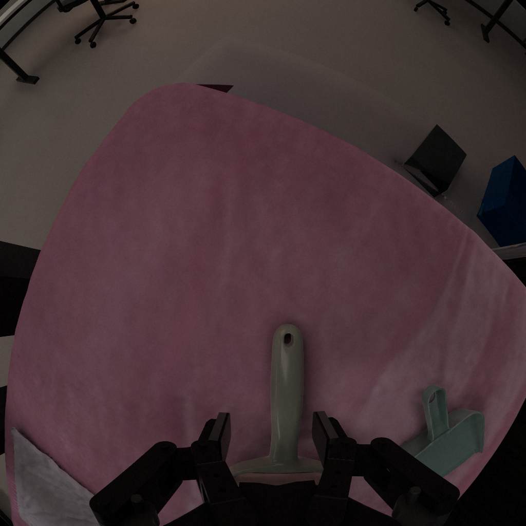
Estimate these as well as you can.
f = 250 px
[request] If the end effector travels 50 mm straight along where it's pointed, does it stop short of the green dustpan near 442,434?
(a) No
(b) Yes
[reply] (a)
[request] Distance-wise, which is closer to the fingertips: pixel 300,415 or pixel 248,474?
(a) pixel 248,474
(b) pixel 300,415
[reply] (b)
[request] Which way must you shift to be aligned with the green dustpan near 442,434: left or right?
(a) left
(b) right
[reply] (b)
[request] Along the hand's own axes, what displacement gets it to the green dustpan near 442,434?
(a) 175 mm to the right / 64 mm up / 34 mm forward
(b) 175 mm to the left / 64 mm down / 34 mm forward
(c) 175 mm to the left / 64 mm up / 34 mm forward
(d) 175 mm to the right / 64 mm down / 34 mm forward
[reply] (d)
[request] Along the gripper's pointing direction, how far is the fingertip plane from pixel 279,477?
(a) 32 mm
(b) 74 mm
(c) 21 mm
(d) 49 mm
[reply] (d)
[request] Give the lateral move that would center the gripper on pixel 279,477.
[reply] 10 mm to the right.
